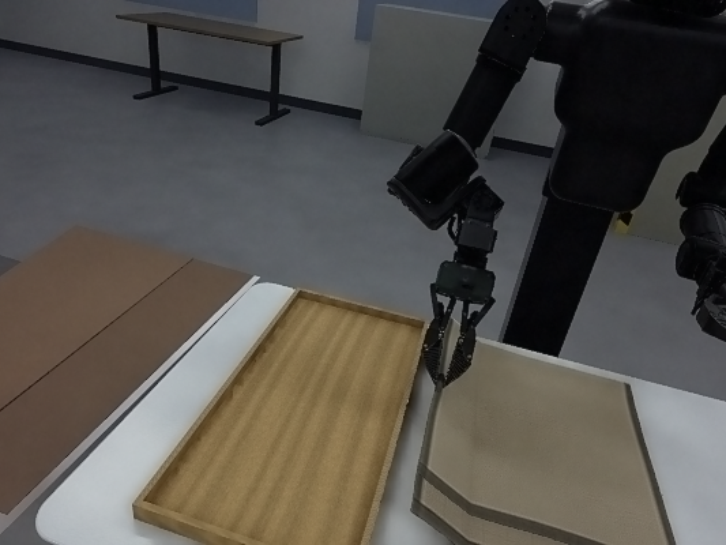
The wooden tray wall at 256,348 — depth?
Options: 53.3 centimetres | 83.8 centimetres
=> 83.8 centimetres
How far are the wooden tray wall at 256,348 and the spot at pixel 101,367 from each other?
Options: 131.7 centimetres | 254.8 centimetres
=> 131.7 centimetres
Which one's further back, the spot at pixel 307,349 or the spot at pixel 548,519?
Options: the spot at pixel 548,519 | the spot at pixel 307,349
=> the spot at pixel 307,349
Tell me the distance from the camera to the spot at pixel 91,536.
Options: 38.4 centimetres | 26.2 centimetres | 56.3 centimetres | 17.9 centimetres
=> 56.3 centimetres
Now determine: the spot at pixel 316,488 or the spot at pixel 56,349, which is farther from the camera?
Options: the spot at pixel 316,488 | the spot at pixel 56,349
=> the spot at pixel 56,349
Okay, the spot at pixel 401,294 versus the spot at pixel 101,367: which one's closer to the camera?
Options: the spot at pixel 101,367 | the spot at pixel 401,294
=> the spot at pixel 101,367
